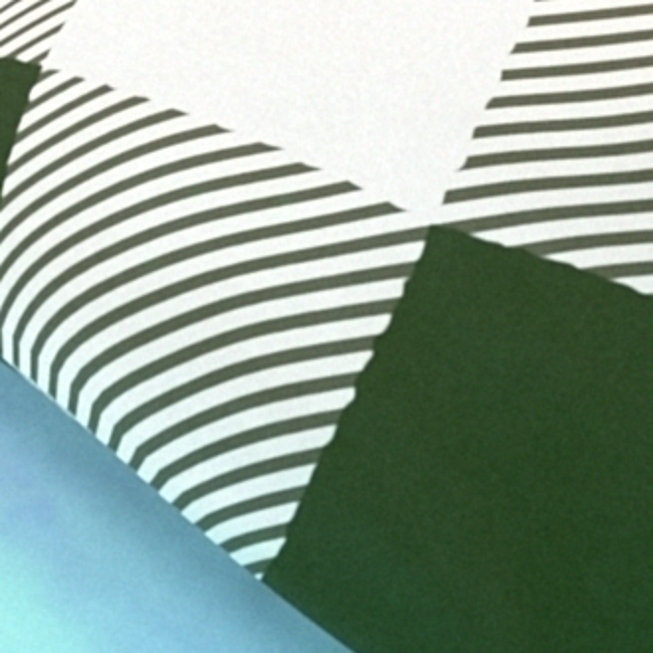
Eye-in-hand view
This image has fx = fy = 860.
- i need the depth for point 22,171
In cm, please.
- 14.7 centimeters.
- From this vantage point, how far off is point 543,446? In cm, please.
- 11.7 centimeters.
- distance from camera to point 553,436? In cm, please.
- 11.6 centimeters.
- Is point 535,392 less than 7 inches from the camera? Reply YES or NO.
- YES.
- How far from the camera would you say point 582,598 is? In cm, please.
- 12.0 centimeters.
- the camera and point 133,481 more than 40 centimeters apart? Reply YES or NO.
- NO.
